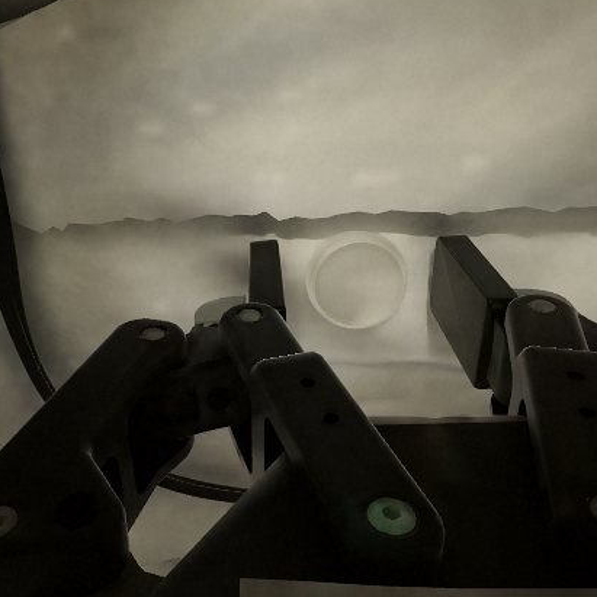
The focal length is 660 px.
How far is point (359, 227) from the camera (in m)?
0.172
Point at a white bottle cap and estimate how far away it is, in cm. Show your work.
Pixel: (358, 288)
Edge pixels: (305, 279), (406, 279)
Apparent size = 406 - 305 = 101 px
Real size ≈ 2.6 cm
Depth = focal length · real size / apparent size = 660 · 2.6 / 101 = 17.0 cm
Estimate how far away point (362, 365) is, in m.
0.200
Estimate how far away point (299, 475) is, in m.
0.088
